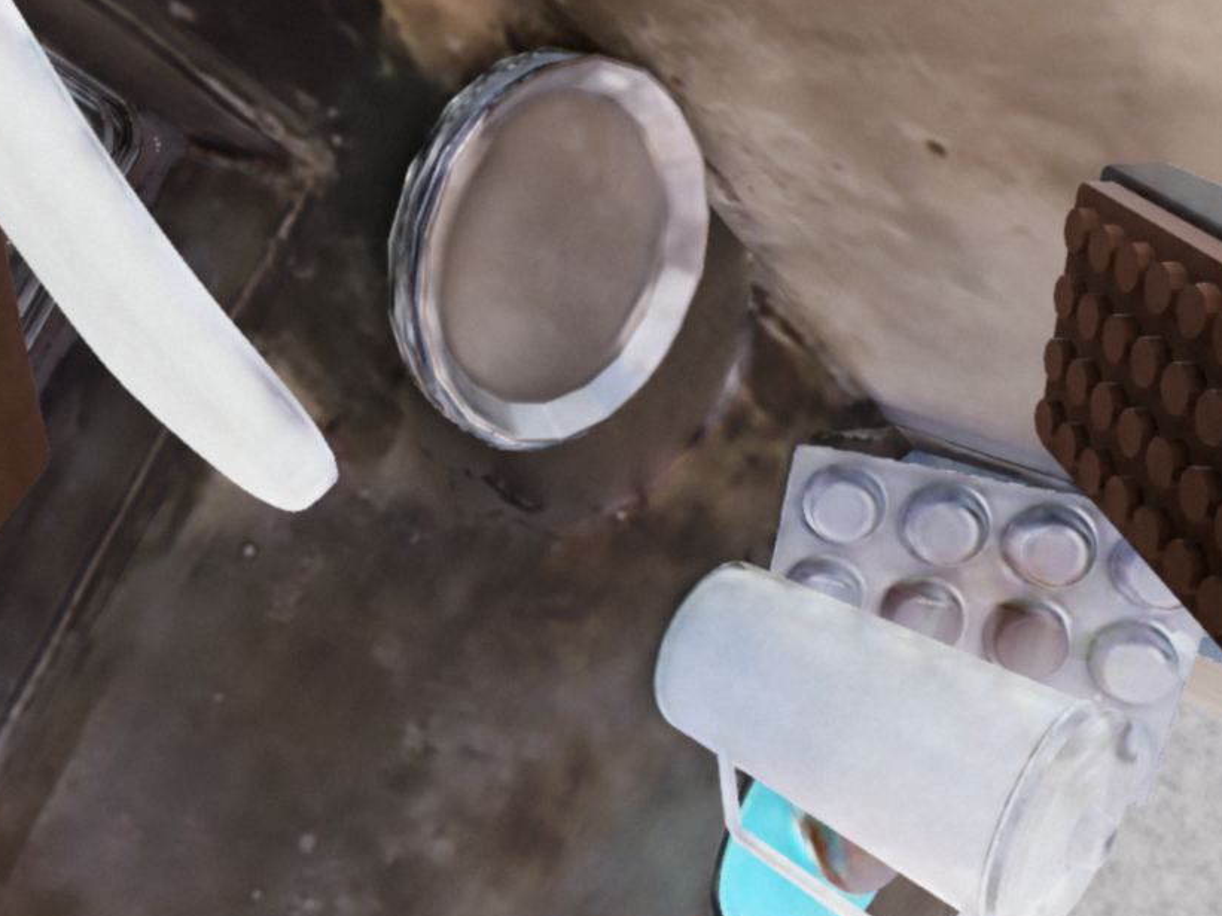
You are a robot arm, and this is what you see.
Could you tell me how long the white lidded container is in the real world? Reply in plain English. Answer: Lengthwise, the white lidded container comes in at around 25.7cm.
How far is the round lid located at (1090,810) located from the white lidded container located at (853,678)? Reply in plain English. Answer: Going straight from the round lid located at (1090,810) to the white lidded container located at (853,678) covers 15.6cm.
Edge to edge, how wide is the white lidded container? Reply in plain English. Answer: The span of the white lidded container from edge to edge is 18.3cm.
distance from camera to the round lid? Reply in plain English. Answer: The estimated depth of the round lid from the camera is 73.5cm.
How far from the camera would you say the round metal plate located at (558,216) is? Reply in plain English. Answer: Along the camera's viewing axis, the round metal plate located at (558,216) is 63.9cm out.
